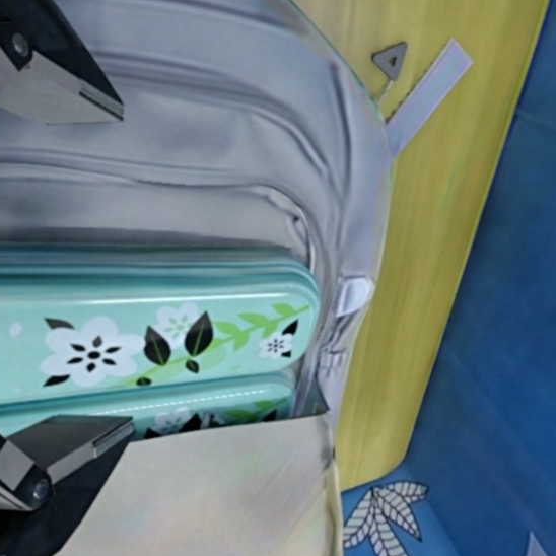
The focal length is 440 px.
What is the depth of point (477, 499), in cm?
45.7
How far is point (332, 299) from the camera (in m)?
0.302
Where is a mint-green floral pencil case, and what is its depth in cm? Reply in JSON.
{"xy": [26, 320], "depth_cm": 18.9}
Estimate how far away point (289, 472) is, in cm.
26.3
